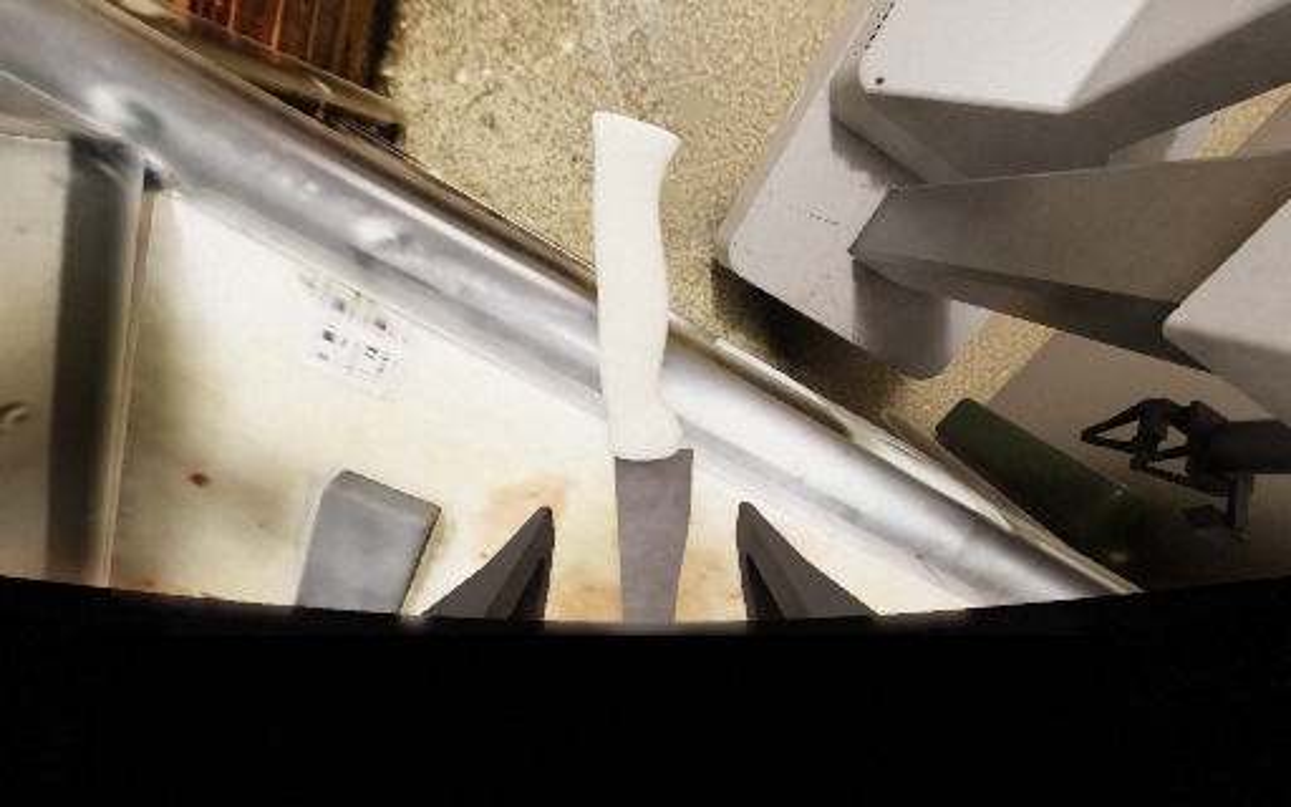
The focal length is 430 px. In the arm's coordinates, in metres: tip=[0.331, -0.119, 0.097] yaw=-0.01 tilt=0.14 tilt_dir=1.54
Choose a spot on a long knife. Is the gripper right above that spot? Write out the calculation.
Long knife: at (619, 142)
Going straight down, the gripper lands at: (644, 437)
Gap right in the picture ~ -0.008 m
Gap up in the picture ~ 0.107 m
Picture right, in the arm's axes = (cos(yaw), sin(yaw)) = (cos(-0.01), sin(-0.01)) = (1.000, -0.010)
Picture up, in the arm's axes = (-sin(yaw), cos(yaw)) = (0.010, 1.000)
Move = gap right * picture right + gap up * picture up = -0.008 * (1.000, -0.010) + 0.107 * (0.010, 1.000) = (-0.007, 0.107) m
New position = tip + move = (0.331, -0.119) + (-0.007, 0.107) = (0.324, -0.012) m
Distance to move = sqrt((-0.007)**2 + 0.107**2) = 0.107 m
Lined up (within 0.02 m)? 0.107 >= 0.02, so no
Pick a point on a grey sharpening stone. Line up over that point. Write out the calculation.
Grey sharpening stone: at (371, 548)
Going straight down, the gripper lands at: (644, 437)
Gap right in the picture ~ -0.128 m
Gap up in the picture ~ -0.058 m
Picture right, in the arm's axes = (cos(yaw), sin(yaw)) = (cos(-0.01), sin(-0.01)) = (1.000, -0.010)
Picture up, in the arm's axes = (-sin(yaw), cos(yaw)) = (0.010, 1.000)
Move = gap right * picture right + gap up * picture up = -0.128 * (1.000, -0.010) + (-0.058) * (0.010, 1.000) = (-0.129, -0.057) m
New position = tip + move = (0.331, -0.119) + (-0.129, -0.057) = (0.202, -0.176) m
Distance to move = sqrt((-0.129)**2 + (-0.057)**2) = 0.141 m
Lined up before moving (within 0.02 m)? 0.141 >= 0.02, so no
